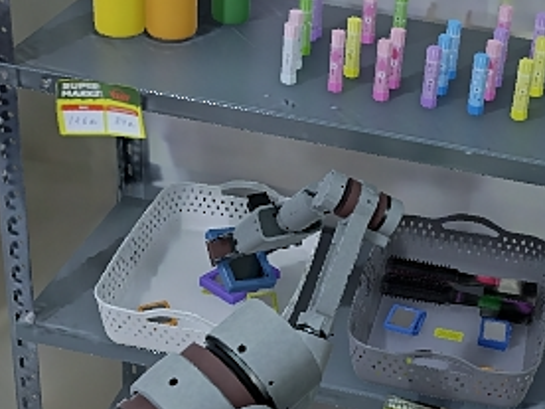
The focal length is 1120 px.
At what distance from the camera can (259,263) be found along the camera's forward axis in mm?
1544

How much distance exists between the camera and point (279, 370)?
81.2 centimetres

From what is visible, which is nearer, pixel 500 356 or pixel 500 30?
pixel 500 30

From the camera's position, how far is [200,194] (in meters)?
1.775

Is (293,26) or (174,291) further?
(174,291)

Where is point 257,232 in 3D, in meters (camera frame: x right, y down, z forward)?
(-0.017, 0.033, 1.358)

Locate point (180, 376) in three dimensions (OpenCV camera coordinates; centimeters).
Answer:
(-6.3, 11.9, 79.8)

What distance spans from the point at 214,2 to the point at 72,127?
10.69 inches

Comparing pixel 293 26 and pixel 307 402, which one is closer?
pixel 307 402

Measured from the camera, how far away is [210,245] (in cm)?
146.0

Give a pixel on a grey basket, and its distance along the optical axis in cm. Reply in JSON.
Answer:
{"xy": [441, 342], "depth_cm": 156.7}

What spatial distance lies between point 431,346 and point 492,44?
1.516ft

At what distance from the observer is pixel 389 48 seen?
1.308 metres

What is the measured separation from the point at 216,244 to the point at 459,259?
44.2 cm

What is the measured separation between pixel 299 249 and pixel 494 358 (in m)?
0.371

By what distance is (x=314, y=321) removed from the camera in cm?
121.4

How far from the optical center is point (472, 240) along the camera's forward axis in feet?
5.579

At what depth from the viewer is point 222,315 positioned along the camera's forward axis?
63.44 inches
